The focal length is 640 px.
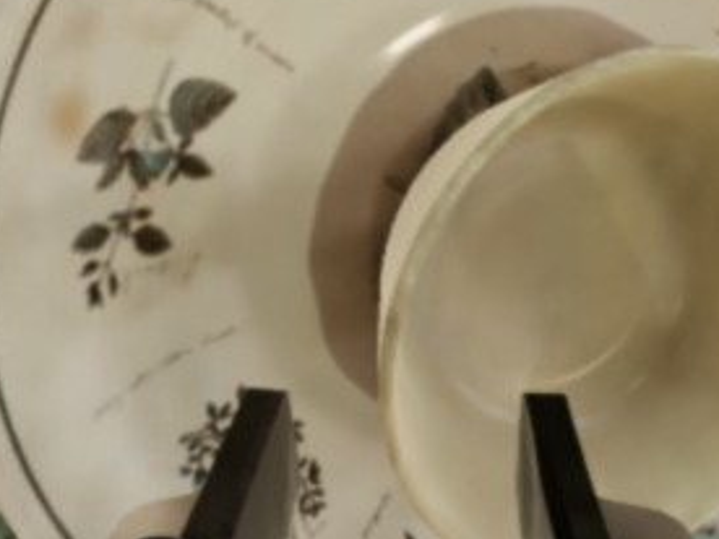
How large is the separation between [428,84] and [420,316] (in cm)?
6.7

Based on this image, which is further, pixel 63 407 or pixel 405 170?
pixel 405 170

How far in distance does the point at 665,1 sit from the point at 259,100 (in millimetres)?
130

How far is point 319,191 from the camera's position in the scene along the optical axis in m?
0.18

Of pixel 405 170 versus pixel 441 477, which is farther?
pixel 405 170

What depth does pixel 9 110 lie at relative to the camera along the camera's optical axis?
0.355ft

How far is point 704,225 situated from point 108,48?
0.603ft

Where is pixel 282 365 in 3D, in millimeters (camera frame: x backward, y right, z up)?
(-196, -24, -29)

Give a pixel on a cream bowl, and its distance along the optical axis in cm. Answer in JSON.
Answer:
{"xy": [683, 193], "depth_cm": 19.1}

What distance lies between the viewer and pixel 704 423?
0.19 m

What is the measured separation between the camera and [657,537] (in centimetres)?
7.1

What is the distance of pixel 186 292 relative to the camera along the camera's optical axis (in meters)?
0.17

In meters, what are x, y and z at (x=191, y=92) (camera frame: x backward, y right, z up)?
(-0.151, -0.042, 0.043)

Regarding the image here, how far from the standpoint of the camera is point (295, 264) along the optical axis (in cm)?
18.7

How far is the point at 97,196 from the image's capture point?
14.2 cm

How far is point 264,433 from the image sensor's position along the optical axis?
93mm

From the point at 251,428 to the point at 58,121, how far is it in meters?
0.08

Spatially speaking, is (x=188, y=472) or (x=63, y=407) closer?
(x=63, y=407)
